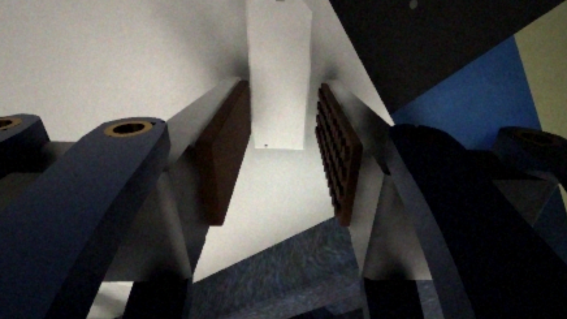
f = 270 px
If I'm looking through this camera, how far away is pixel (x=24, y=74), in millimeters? approximately 103 mm
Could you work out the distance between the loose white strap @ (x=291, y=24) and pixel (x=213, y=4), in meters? approximately 0.025 m
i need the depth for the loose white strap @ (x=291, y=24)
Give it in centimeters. approximately 8.6 cm
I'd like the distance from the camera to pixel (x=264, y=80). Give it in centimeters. approximately 9.6 cm
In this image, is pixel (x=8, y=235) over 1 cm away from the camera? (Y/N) Y
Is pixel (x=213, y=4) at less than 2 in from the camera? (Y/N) N
